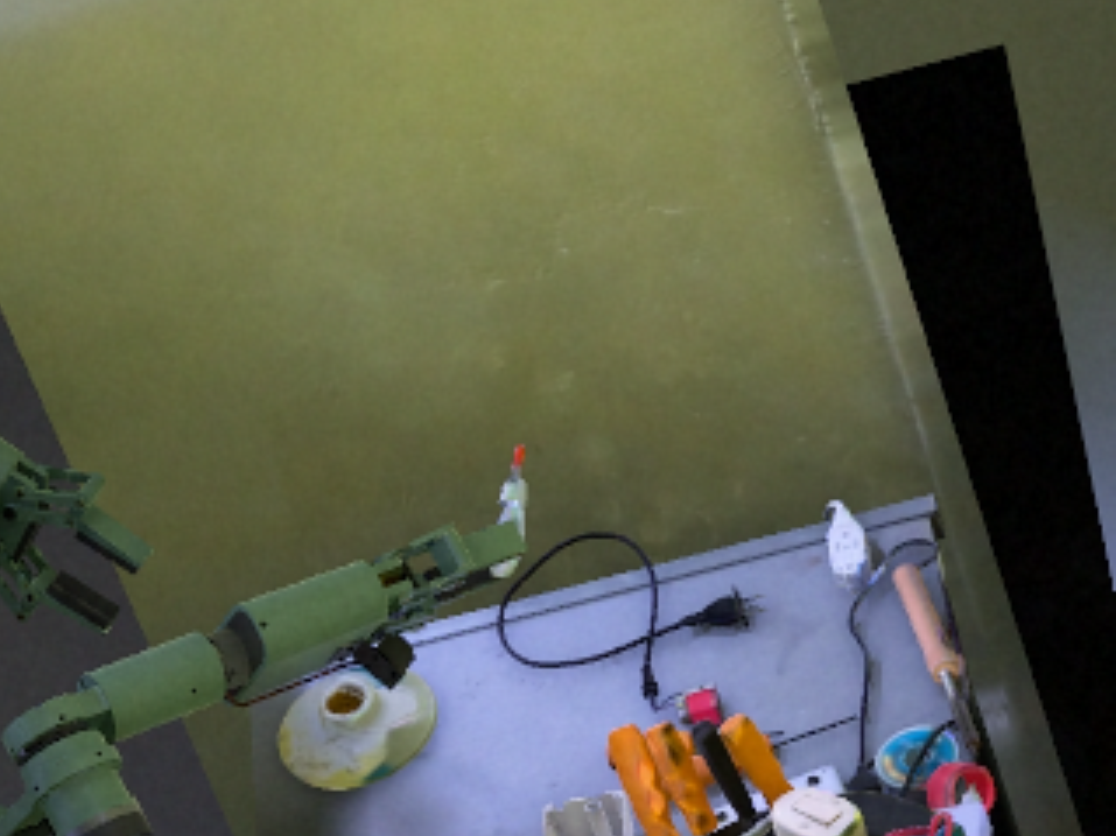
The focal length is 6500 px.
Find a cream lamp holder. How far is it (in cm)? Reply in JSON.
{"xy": [320, 750], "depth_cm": 451.5}
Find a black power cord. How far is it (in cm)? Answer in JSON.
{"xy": [732, 613], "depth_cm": 448.7}
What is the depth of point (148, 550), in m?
4.478
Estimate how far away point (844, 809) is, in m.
4.045
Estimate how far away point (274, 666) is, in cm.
407.2
